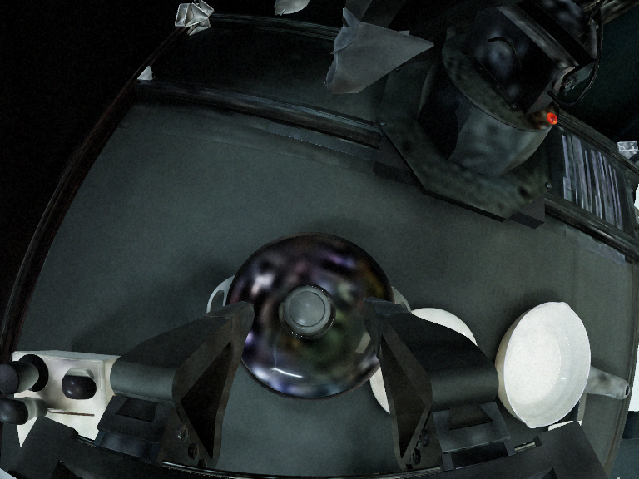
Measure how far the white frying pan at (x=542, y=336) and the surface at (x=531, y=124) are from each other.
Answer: 8.1 in
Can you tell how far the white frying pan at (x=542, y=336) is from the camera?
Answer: 9.9 in
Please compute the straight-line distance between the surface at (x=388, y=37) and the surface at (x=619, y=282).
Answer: 17.0 in
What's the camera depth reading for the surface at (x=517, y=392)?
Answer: 9.3 in
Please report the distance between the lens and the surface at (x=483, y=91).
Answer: 8.3 in
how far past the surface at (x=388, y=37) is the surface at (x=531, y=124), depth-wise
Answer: 4.9 in
